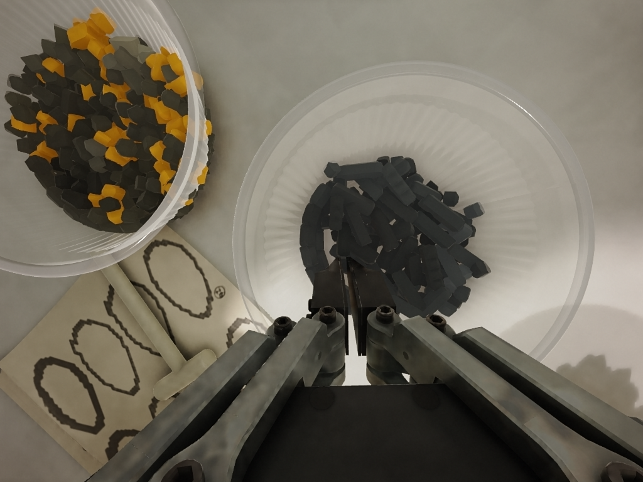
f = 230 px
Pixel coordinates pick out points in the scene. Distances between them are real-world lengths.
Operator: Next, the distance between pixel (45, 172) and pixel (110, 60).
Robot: 7.4 centimetres
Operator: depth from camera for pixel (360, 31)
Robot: 14.5 centimetres
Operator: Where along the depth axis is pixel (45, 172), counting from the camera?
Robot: 13.3 centimetres
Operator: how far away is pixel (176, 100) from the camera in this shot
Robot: 12.5 centimetres
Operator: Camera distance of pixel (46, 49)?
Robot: 12.8 centimetres
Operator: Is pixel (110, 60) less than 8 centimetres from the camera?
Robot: no
